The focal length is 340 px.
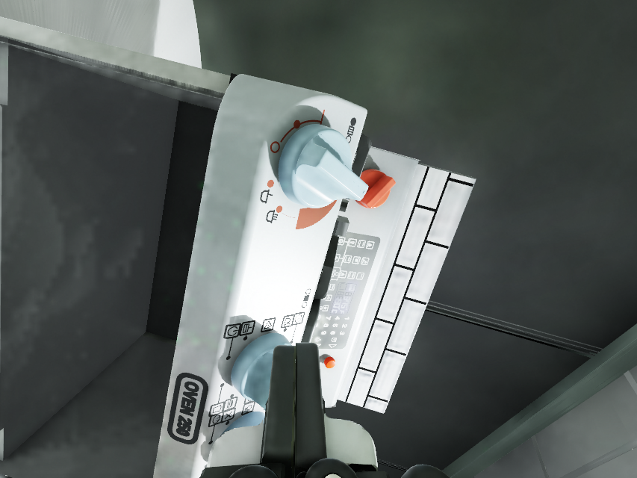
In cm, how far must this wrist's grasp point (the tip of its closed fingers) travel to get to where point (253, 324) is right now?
8.1

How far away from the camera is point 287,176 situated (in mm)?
156

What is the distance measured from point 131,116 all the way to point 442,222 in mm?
369

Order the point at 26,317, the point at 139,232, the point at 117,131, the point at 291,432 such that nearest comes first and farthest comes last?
the point at 291,432, the point at 26,317, the point at 117,131, the point at 139,232

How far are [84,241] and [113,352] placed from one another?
7.50 inches

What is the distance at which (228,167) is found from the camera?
155 millimetres

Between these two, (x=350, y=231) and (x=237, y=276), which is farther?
(x=350, y=231)

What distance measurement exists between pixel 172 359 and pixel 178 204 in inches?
8.68

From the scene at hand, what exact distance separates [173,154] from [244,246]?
0.336 m

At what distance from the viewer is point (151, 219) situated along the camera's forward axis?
1.425 ft

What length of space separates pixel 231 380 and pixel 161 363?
325 millimetres

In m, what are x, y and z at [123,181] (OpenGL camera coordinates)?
(-0.210, 0.062, -0.352)

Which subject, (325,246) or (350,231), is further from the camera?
(350,231)

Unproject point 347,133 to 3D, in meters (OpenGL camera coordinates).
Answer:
(0.015, 0.056, -0.180)

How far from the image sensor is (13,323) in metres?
0.259

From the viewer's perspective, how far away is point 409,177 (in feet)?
1.289

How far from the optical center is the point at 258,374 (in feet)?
0.615

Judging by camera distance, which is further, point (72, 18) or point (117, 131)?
point (72, 18)

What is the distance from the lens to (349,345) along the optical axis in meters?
0.449

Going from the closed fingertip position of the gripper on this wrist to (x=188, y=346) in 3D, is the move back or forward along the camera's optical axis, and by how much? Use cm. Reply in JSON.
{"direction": "forward", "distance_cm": 6.9}

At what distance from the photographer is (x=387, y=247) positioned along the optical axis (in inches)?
16.41

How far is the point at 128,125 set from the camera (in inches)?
13.23

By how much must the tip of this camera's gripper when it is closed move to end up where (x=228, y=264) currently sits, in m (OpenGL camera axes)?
(-0.036, 0.029, -0.056)

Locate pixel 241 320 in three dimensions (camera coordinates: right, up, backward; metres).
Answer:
(-0.041, -0.044, -0.179)

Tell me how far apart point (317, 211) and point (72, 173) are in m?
0.234

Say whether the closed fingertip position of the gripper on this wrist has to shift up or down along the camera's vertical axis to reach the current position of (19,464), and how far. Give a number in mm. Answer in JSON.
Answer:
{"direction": "down", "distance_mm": 162}

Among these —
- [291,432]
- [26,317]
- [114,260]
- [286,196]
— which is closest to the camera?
[291,432]
